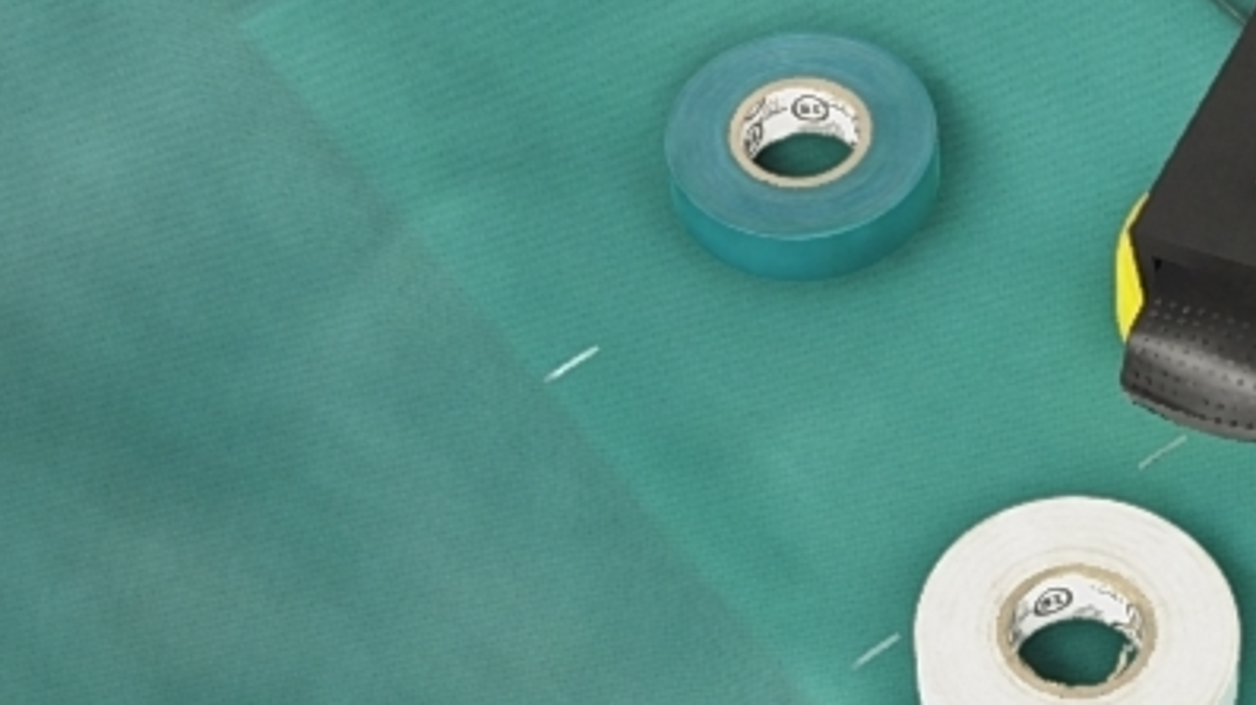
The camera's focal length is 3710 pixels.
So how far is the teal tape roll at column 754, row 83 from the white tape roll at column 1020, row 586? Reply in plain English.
Approximately 17.6 cm.
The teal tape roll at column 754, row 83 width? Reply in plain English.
I'd say 7.2 cm.
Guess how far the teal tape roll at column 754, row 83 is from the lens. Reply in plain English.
It's 100.1 cm away.
